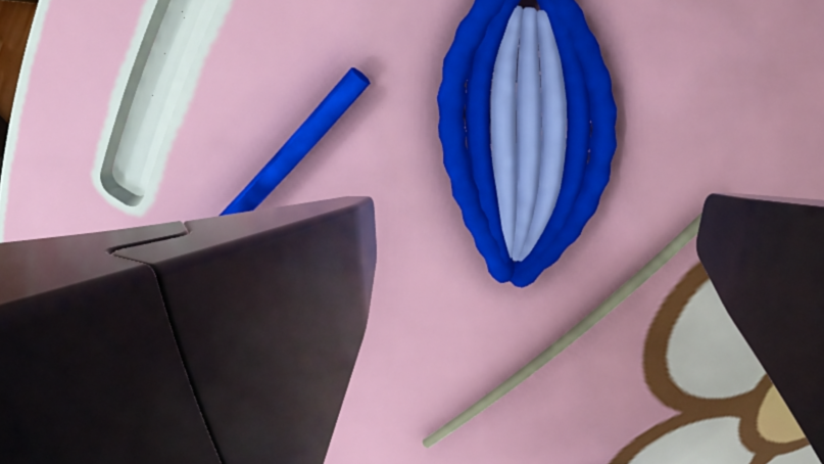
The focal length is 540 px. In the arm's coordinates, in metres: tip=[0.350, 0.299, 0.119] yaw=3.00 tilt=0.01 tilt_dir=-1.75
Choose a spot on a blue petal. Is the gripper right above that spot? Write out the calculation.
Blue petal: at (522, 226)
Where the gripper would land: (515, 141)
Offset right in the picture ≈ 0.002 m
Offset up in the picture ≈ -0.020 m
Picture right, in the arm's axes = (cos(yaw), sin(yaw)) = (cos(3.00), sin(3.00)) = (-0.990, 0.141)
Picture up, in the arm's axes = (-sin(yaw), cos(yaw)) = (-0.141, -0.990)
Move = offset right × picture right + offset up × picture up = 0.002 × (-0.990, 0.141) + (-0.020) × (-0.141, -0.990) = (0.001, 0.020) m
New position = tip + move = (0.350, 0.299) + (0.001, 0.020) = (0.351, 0.319) m
Distance to move = √(0.001² + 0.020²) = 0.02002 m
Lined up (within 0.02 m)? 0.02002 ≥ 0.02, so no
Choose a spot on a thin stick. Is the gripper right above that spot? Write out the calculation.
Thin stick: at (689, 229)
Where the gripper would land: (515, 141)
Offset right in the picture ≈ 0.047 m
Offset up in the picture ≈ -0.024 m
Picture right, in the arm's axes = (cos(yaw), sin(yaw)) = (cos(3.00), sin(3.00)) = (-0.990, 0.141)
Picture up, in the arm's axes = (-sin(yaw), cos(yaw)) = (-0.141, -0.990)
Move = offset right × picture right + offset up × picture up = 0.047 × (-0.990, 0.141) + (-0.024) × (-0.141, -0.990) = (-0.043, 0.030) m
New position = tip + move = (0.350, 0.299) + (-0.043, 0.030) = (0.307, 0.329) m
Distance to move = √((-0.043)² + 0.030²) = 0.052 m
Lined up (within 0.02 m)? 0.052 ≥ 0.02, so no
